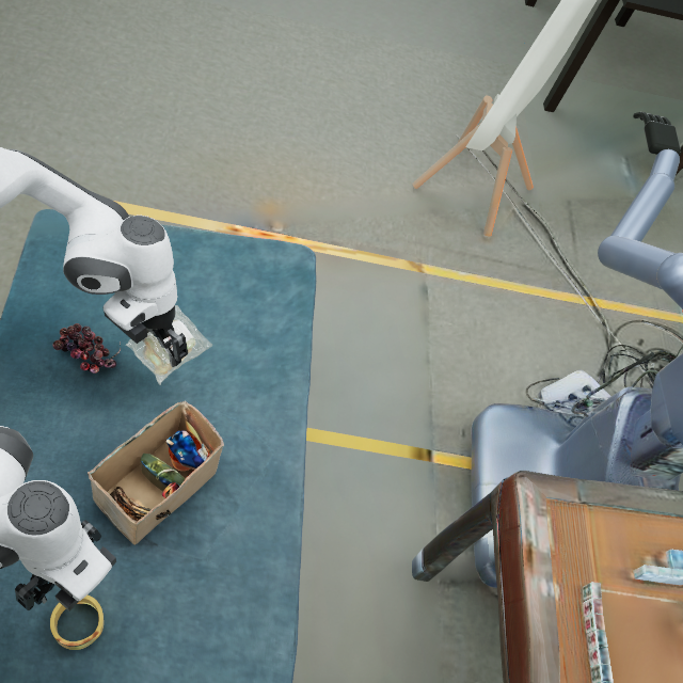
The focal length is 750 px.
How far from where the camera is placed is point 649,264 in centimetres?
158.7

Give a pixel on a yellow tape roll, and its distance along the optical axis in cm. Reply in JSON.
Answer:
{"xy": [52, 623], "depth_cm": 136.0}

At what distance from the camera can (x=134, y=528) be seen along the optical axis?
1.40 m

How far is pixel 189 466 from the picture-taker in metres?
1.53

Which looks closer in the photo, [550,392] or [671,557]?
[671,557]

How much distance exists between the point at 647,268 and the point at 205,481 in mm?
1038

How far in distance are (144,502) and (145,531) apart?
0.08 metres

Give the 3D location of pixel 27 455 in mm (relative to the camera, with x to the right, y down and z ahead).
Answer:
(-427, 154, 1020)

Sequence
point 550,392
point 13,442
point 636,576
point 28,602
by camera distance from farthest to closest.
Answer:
point 550,392 > point 636,576 > point 28,602 > point 13,442

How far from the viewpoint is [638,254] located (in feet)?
5.35

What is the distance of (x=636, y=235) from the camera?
1.75 m

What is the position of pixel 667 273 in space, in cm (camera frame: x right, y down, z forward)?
(65.9, -13.7, 151.8)

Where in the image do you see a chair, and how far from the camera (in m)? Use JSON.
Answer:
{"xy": [508, 101], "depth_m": 2.848}

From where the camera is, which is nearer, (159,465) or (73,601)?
(73,601)

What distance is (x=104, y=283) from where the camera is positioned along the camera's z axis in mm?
1255

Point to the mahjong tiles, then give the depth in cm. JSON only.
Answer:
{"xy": [600, 639], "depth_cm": 156.2}

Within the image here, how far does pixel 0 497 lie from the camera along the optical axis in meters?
0.94

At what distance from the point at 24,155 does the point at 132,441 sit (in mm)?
567

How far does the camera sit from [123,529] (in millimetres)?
1480

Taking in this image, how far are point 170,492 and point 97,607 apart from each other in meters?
0.25
